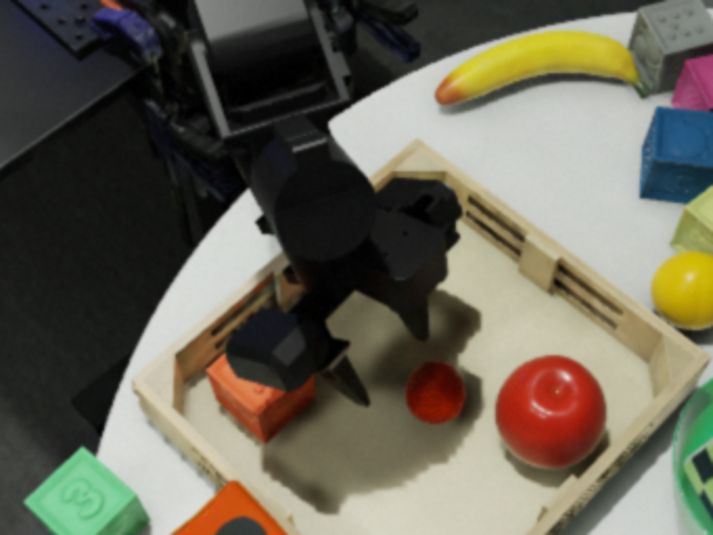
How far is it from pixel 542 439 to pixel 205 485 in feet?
0.797

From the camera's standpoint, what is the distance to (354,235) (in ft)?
2.005

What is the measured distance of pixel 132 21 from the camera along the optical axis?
93.3cm

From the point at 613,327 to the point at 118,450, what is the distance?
383 mm

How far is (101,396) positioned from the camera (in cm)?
153.2

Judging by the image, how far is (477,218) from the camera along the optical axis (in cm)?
91.1

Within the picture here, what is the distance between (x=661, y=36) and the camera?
960 mm

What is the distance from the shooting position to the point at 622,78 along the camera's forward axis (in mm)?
991

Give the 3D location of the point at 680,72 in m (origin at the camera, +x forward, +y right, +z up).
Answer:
(0.976, 0.275, 0.166)

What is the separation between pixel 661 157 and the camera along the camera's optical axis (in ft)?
2.922

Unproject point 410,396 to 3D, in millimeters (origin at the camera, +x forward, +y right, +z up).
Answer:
(803, 39, -92)

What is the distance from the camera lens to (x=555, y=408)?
75.8cm

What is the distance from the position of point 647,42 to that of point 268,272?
39.1cm

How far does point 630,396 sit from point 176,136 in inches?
17.83
